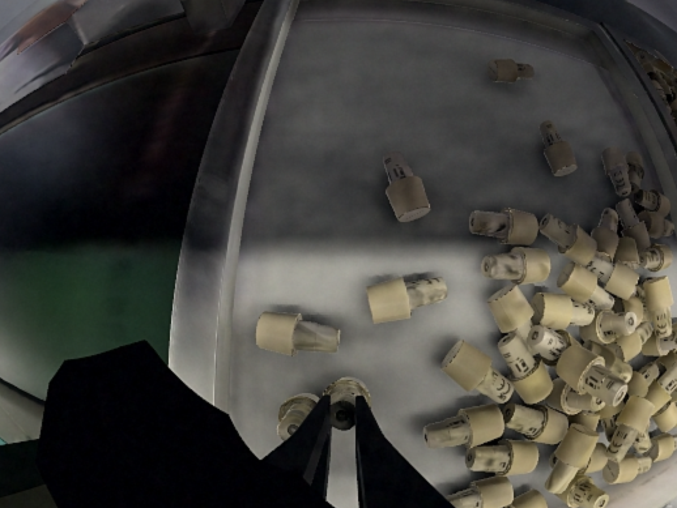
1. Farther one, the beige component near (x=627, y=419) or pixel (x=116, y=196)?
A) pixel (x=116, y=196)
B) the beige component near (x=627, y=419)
A
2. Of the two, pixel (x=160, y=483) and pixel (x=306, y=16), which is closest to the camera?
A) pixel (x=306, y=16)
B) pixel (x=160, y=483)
B
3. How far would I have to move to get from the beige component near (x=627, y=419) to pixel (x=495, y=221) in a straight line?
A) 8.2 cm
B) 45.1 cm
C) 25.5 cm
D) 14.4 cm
D
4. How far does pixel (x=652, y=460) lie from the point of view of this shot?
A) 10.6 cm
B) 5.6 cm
A
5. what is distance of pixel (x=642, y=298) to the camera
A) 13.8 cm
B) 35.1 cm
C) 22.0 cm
A
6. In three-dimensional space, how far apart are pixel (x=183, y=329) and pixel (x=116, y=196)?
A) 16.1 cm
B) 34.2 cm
A
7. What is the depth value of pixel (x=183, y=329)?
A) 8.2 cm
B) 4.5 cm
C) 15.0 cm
C
